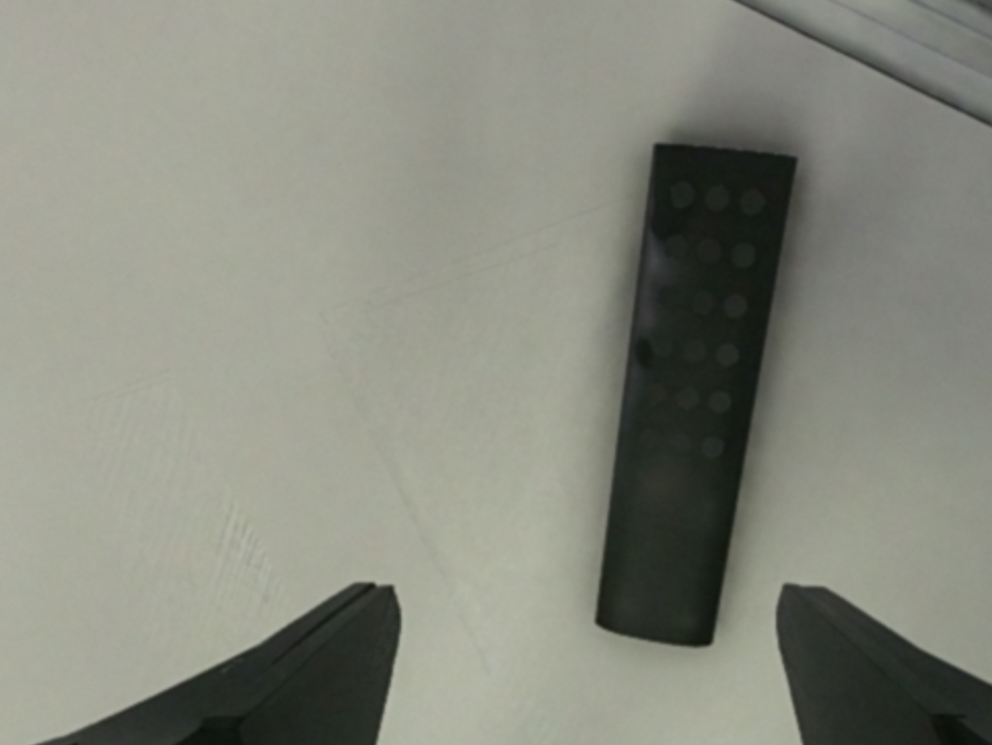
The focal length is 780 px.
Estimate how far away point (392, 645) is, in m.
0.154
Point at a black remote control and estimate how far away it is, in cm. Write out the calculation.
Pixel: (721, 243)
Edge pixels: (655, 641), (726, 148)
Apparent size = √((726 − 655)² + (641 − 148)²) = 498 px
True size ≈ 15.0 cm
Depth = focal length × true size / apparent size = 780 × 15.0 / 498 = 23.5 cm
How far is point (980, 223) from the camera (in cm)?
21.9
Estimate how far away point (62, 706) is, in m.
0.331
